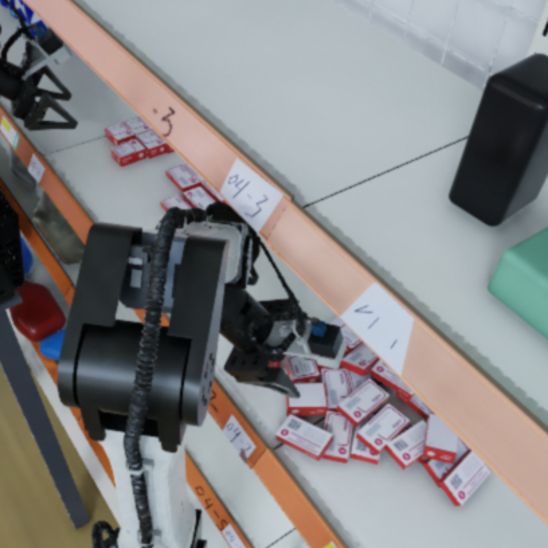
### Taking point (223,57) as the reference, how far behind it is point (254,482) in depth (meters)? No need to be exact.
by 0.46 m

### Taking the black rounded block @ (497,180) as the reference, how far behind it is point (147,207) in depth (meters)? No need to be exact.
by 0.64 m

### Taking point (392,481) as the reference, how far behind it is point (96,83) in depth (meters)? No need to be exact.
by 0.63 m

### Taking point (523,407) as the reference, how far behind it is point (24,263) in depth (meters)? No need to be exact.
by 1.73 m

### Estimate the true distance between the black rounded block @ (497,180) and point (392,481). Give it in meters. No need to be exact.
~0.44 m

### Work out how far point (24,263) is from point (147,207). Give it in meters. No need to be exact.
Best guess: 1.16 m.

